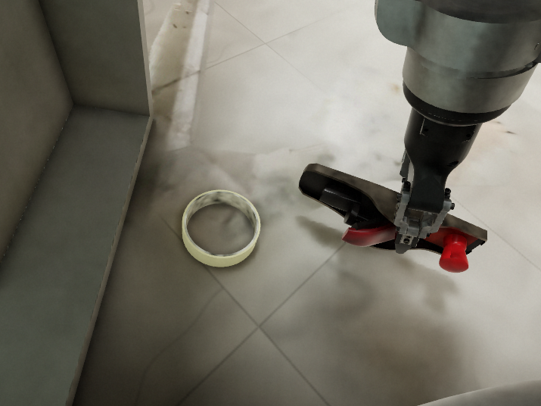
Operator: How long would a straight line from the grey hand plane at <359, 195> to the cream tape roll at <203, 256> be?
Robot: roughly 6.8 inches
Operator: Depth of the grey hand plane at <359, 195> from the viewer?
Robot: roughly 14.9 inches
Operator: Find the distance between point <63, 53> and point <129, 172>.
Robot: roughly 5.4 inches
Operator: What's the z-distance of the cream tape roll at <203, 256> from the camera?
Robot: roughly 14.7 inches
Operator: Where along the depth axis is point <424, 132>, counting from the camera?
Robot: roughly 9.9 inches
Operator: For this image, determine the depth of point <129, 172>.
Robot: roughly 16.0 inches
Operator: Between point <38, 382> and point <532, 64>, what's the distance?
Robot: roughly 15.7 inches
